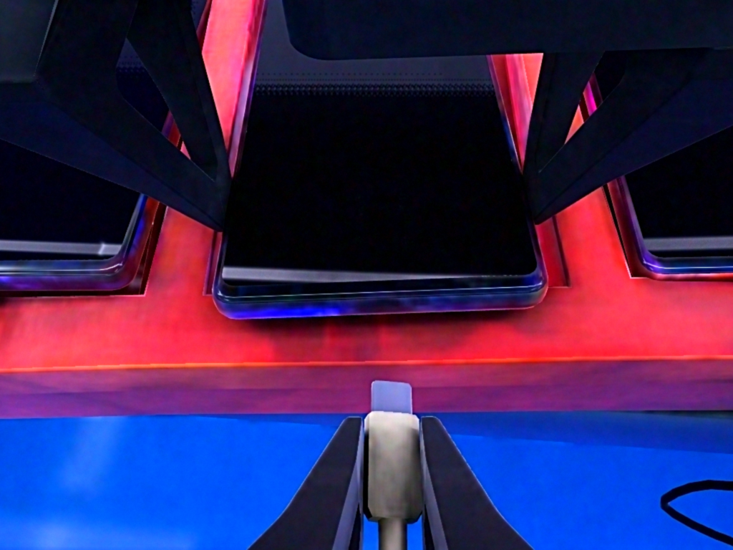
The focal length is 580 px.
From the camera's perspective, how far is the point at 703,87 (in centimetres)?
7.6

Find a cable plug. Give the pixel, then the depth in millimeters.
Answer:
(396, 460), 105 millimeters

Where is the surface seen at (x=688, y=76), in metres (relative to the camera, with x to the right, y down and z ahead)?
(0.042, -0.026, 0.074)

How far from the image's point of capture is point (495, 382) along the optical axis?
0.14 m

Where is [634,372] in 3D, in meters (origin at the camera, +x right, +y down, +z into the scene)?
(0.064, 0.023, 0.138)

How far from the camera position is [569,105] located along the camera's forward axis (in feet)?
0.43

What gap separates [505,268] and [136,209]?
0.318 feet

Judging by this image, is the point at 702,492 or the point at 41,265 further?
the point at 702,492

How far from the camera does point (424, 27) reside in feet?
0.23

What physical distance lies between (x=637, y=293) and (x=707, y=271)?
0.056ft

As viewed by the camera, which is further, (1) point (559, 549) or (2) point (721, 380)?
(1) point (559, 549)

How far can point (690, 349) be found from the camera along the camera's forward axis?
0.13 m

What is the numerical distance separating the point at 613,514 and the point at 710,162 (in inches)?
32.83

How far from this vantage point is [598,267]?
0.14 meters

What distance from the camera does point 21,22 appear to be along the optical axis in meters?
0.08

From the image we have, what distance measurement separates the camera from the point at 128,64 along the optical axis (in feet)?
0.63

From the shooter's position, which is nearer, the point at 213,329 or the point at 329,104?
the point at 213,329

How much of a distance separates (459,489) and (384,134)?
108 millimetres

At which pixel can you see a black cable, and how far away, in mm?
(696, 527), 311 mm
